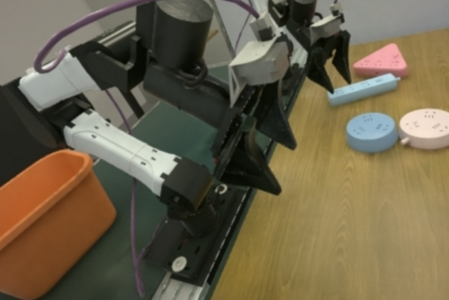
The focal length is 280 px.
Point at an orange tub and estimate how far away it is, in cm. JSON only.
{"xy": [58, 219], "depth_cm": 57.0}
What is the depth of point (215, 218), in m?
0.545
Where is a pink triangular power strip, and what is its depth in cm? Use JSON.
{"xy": [391, 58], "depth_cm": 79.7}
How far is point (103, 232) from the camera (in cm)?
66.1
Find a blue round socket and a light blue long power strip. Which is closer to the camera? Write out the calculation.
Blue round socket: at (367, 127), depth ≈ 60.7 cm
Light blue long power strip: at (348, 90), depth ≈ 75.8 cm
Compare the depths: 60.7 < 75.8
Closer to the camera: blue round socket
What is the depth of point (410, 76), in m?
0.764
